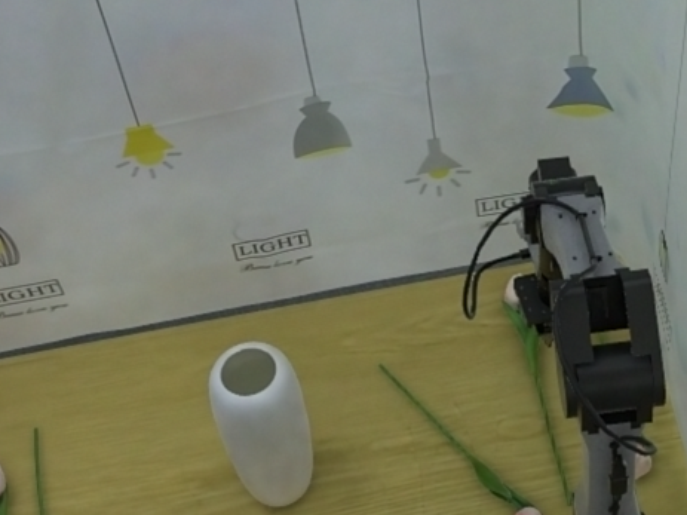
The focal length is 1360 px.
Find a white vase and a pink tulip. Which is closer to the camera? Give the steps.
White vase: pixel (273, 399), depth ≈ 141.5 cm
Pink tulip: pixel (514, 306), depth ≈ 173.7 cm
Compare the depths: 141.5 < 173.7
Closer: white vase
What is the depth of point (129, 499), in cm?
160.3
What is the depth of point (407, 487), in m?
1.600
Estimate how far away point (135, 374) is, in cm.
171.2
